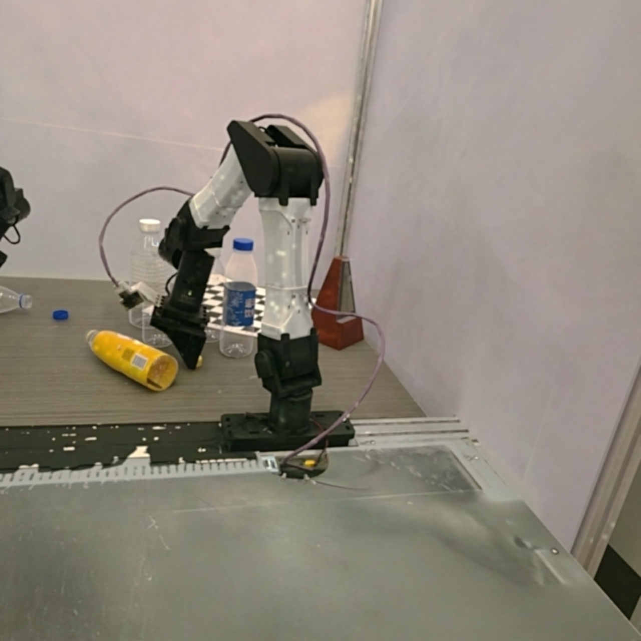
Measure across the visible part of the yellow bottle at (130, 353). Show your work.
True size ≈ 6.0 cm
Edge pixels: (121, 372), (137, 340)
Apparent size = √((137 - 121)² + (372 - 340)²) = 36 px
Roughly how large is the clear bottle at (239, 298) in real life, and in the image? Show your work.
True size ≈ 21.4 cm
Edge pixels: (236, 357), (242, 249)
Apparent size = √((242 - 236)² + (357 - 249)²) = 108 px
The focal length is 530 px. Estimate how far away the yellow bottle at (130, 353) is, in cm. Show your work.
Distance from the camera = focal length × true size / apparent size = 530 × 6.0 / 36 = 88.3 cm
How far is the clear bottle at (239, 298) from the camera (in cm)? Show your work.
Distance from the camera = focal length × true size / apparent size = 530 × 21.4 / 108 = 105.0 cm
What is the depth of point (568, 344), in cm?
68.6
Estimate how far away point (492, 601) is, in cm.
57.2
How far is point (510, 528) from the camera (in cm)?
68.4
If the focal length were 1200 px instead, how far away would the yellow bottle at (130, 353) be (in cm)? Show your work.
Distance from the camera = focal length × true size / apparent size = 1200 × 6.0 / 36 = 200.0 cm
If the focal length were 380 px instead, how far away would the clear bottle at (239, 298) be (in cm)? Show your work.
Distance from the camera = focal length × true size / apparent size = 380 × 21.4 / 108 = 75.3 cm
